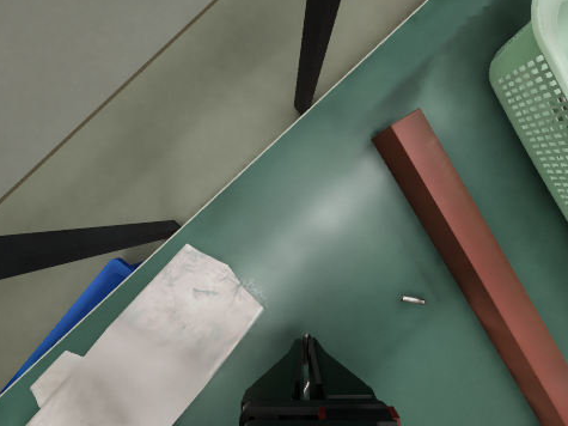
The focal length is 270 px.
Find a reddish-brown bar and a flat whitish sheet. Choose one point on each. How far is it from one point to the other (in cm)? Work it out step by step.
Reddish-brown bar: at (518, 329), depth ≈ 19.9 cm
Flat whitish sheet: at (195, 310), depth ≈ 21.4 cm
Gap across the image ≈ 24.9 cm
Depth gap = 21.4 - 19.9 = 1.5 cm
Distance = √(gap across the image² + depth gap²) = √(24.9² + 1.5²) = 24.9 cm
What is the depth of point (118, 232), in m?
0.586
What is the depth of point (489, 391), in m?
0.234
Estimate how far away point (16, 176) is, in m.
0.891
